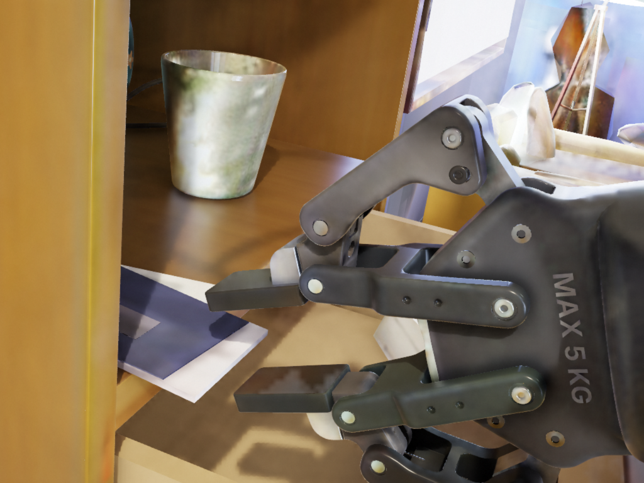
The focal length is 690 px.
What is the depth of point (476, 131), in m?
0.178
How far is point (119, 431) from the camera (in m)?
0.386
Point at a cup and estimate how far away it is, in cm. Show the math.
Position in the image: (207, 152)
Edges: (166, 124), (271, 124)
Size in the image = 271 - 166 = 105 px
Actual size ≈ 6.0 cm
Depth = focal length * actual size / size in the image = 690 * 6.0 / 105 = 39.4 cm
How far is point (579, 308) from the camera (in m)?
0.181
